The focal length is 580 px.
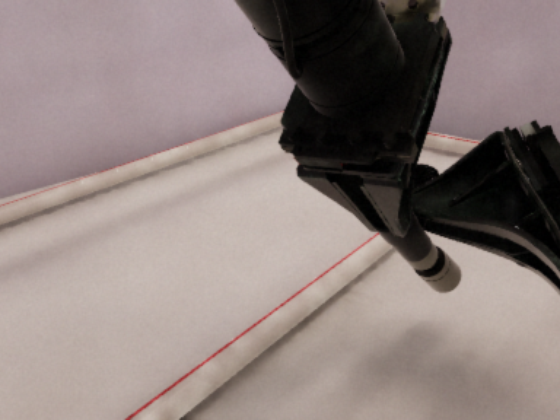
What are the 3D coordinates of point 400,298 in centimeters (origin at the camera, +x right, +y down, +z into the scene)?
(11.2, 8.2, 53.1)

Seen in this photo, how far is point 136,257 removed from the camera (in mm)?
609

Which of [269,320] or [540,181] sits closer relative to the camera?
[540,181]

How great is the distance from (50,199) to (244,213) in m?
0.235

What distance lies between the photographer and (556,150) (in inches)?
13.26

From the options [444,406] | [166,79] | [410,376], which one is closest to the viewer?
[444,406]

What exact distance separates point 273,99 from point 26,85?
45.7 cm

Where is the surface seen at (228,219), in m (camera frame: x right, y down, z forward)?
(-0.062, 0.011, 0.693)

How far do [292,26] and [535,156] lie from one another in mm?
200

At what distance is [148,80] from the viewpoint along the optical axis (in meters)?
0.885

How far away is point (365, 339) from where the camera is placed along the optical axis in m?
0.476

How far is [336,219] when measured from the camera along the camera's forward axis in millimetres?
690

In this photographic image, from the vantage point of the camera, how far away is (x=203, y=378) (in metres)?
0.398

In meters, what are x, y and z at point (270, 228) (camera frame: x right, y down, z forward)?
(-0.011, 0.021, 0.670)

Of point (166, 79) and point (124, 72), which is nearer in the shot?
point (124, 72)

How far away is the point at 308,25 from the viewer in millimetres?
251

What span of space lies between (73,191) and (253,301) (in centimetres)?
32.7

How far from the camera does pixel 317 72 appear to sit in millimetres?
276

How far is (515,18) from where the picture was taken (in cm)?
88.3

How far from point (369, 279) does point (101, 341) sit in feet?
0.828

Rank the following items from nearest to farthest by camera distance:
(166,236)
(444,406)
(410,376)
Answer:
(444,406) → (410,376) → (166,236)

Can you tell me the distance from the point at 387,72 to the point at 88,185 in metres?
0.549
